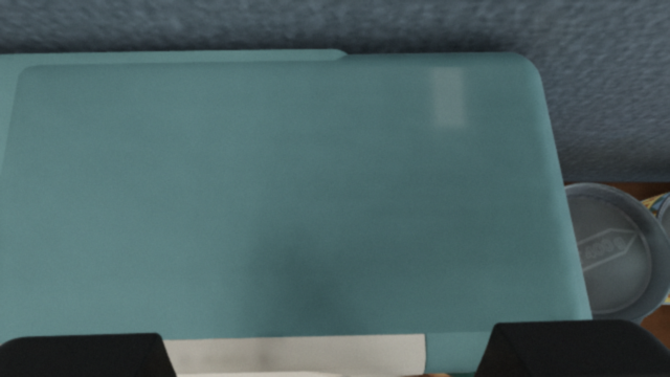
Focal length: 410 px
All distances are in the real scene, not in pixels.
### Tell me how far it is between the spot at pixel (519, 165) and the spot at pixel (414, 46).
Approximately 5.7 cm.

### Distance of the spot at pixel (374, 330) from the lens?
Approximately 11.6 cm.

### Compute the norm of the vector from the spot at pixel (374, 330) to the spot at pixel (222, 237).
Approximately 5.2 cm.

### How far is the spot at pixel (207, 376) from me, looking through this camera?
Approximately 11.5 cm.

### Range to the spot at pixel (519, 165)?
Approximately 12.9 cm.

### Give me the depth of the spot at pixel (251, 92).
Approximately 13.5 cm.

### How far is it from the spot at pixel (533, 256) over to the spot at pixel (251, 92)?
Approximately 10.1 cm.

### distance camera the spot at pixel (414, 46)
Approximately 14.9 cm.

